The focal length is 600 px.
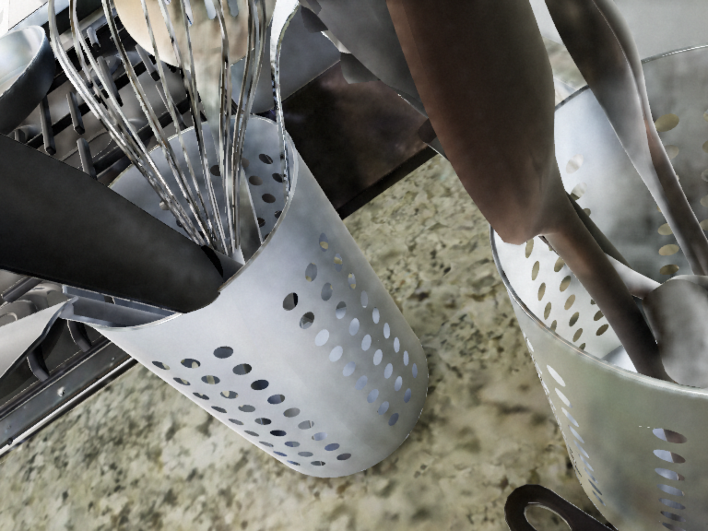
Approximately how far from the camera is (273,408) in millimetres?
276

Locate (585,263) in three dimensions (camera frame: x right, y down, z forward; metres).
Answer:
(0.061, -0.001, 0.160)

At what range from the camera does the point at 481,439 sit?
13.06 inches

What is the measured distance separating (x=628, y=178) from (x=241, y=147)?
0.160m

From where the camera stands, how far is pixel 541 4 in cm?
34.0

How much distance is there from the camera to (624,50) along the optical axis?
15.2 cm

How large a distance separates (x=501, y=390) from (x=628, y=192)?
144 millimetres

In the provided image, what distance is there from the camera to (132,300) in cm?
15.9

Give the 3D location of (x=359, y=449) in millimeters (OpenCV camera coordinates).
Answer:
(3, 100, 325)

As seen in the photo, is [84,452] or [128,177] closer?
[128,177]

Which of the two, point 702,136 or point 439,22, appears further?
point 702,136

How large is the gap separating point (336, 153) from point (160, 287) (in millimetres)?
292

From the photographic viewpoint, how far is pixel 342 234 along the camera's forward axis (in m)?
0.275

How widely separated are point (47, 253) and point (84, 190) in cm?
6.1

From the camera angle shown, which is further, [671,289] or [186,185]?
[186,185]

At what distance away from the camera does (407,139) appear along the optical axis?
472mm

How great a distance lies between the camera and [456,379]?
358mm
